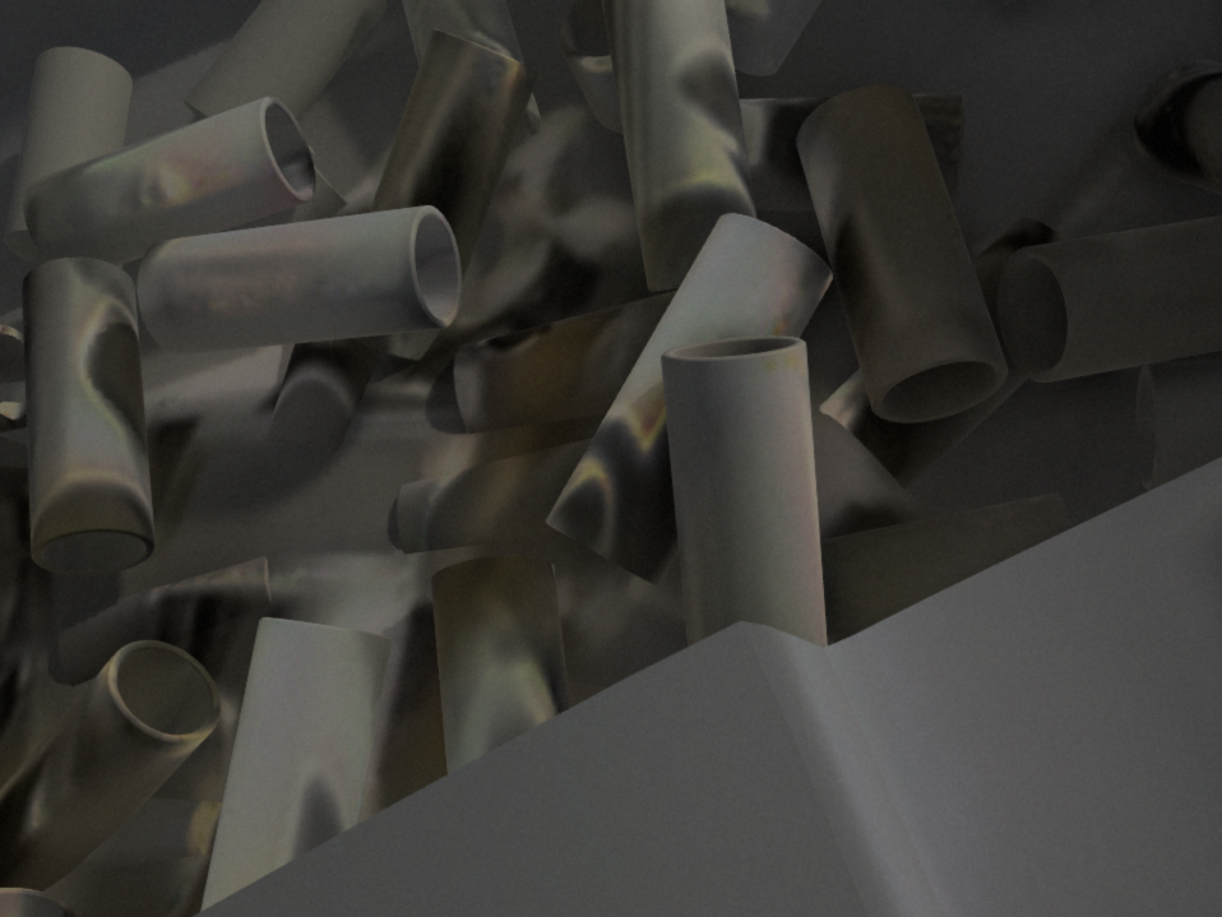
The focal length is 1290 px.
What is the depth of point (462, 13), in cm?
25.0
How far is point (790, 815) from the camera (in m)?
0.091
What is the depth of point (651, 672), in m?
0.097
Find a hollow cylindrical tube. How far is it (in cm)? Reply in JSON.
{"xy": [1211, 295], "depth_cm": 18.6}
